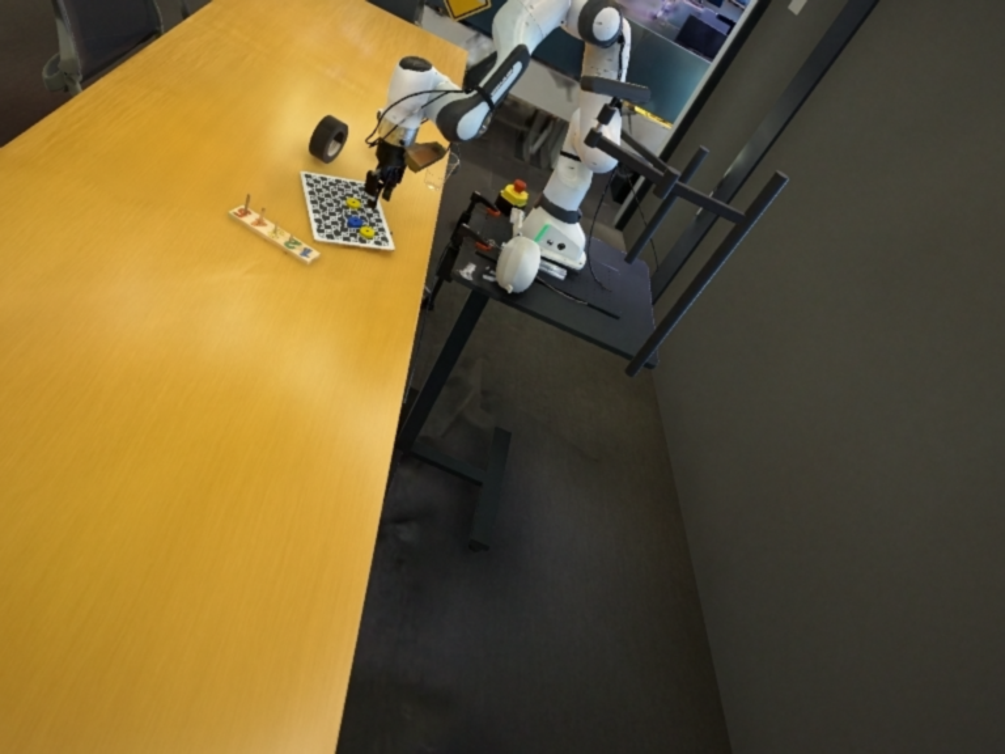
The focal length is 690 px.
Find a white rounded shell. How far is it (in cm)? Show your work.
Position in the image: (516, 276)
Edges: (503, 248), (540, 258)
Size in the image = √((540 − 503)² + (258 − 248)²) = 38 px
Actual size ≈ 9.7 cm
Distance = focal length × actual size ÷ size in the image = 690 × 9.7 ÷ 38 = 176.1 cm
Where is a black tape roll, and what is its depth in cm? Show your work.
Position in the image: (325, 148)
Edges: (318, 159), (338, 119)
Size in the image = √((338 − 318)² + (159 − 119)²) = 45 px
Actual size ≈ 12.2 cm
Distance = focal length × actual size ÷ size in the image = 690 × 12.2 ÷ 45 = 187.1 cm
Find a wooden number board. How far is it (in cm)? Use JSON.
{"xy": [282, 236], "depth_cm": 159.3}
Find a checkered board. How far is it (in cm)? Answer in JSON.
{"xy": [322, 193], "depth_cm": 179.7}
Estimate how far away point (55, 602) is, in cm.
87.1
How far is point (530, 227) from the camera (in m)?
1.981
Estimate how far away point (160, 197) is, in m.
1.520
